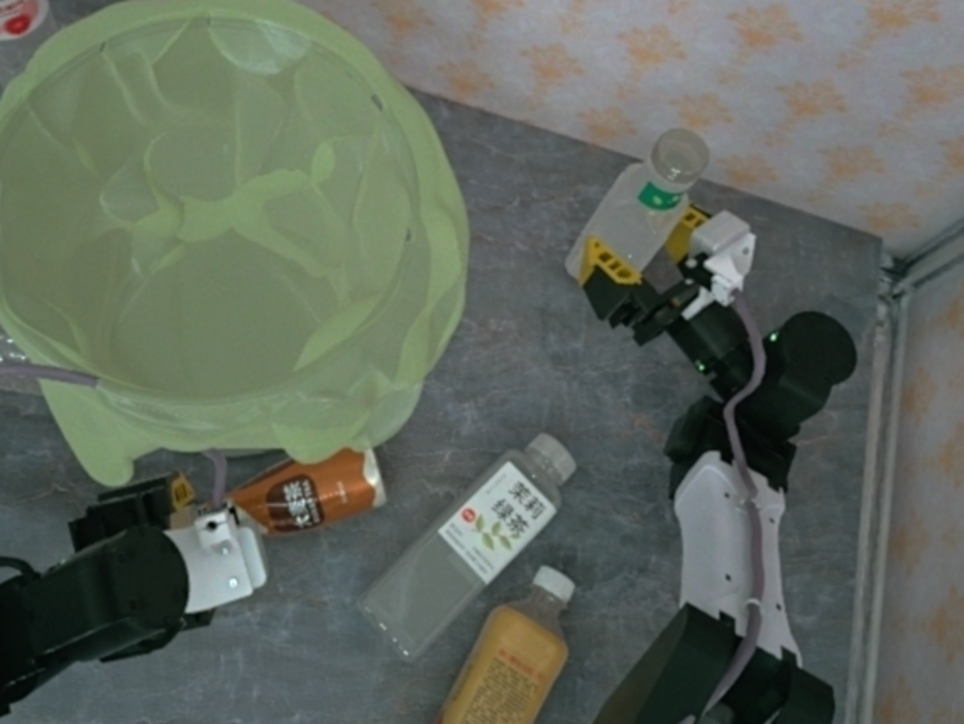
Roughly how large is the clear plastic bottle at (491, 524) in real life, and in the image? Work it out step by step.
True span ≈ 19.0 cm
Endpoints: (380, 635), (556, 460)
Span in the image = √((556 − 380)² + (635 − 460)²) = 248 px
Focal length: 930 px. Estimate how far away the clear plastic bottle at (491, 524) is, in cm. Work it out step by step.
Distance from the camera = focal length × true span ÷ span in the image = 930 × 19.0 ÷ 248 = 71.2 cm
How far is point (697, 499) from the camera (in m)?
0.656
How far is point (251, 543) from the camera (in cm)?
60.3
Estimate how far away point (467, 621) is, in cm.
73.6
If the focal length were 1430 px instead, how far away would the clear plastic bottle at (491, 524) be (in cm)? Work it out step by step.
Distance from the camera = focal length × true span ÷ span in the image = 1430 × 19.0 ÷ 248 = 109.6 cm
